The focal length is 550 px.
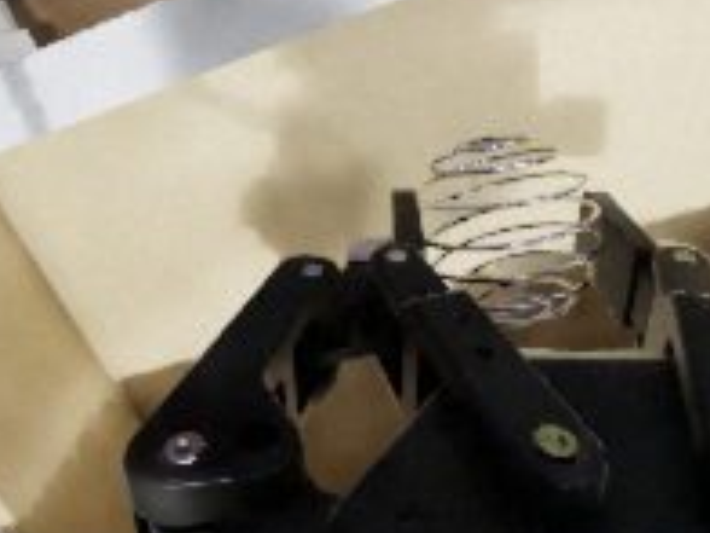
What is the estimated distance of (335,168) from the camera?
268mm

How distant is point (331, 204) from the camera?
0.278m

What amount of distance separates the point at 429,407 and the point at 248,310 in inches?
1.51

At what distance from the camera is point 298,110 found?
254mm

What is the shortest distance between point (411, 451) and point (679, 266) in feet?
0.244

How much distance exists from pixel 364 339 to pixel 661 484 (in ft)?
0.206

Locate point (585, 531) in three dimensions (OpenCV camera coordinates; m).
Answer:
(0.028, 0.030, 0.072)

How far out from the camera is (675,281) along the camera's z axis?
111mm

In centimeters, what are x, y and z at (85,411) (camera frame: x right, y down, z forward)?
(-14.5, 7.2, 31.7)

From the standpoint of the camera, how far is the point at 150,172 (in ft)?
0.898

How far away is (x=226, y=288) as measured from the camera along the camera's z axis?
30.7cm

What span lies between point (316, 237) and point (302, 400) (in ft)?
0.577

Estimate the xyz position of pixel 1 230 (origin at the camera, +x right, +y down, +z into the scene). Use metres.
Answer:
(-0.181, -0.023, 0.286)

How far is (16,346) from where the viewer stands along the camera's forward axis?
0.925 feet

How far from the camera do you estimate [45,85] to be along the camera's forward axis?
130mm

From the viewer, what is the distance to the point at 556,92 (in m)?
0.243
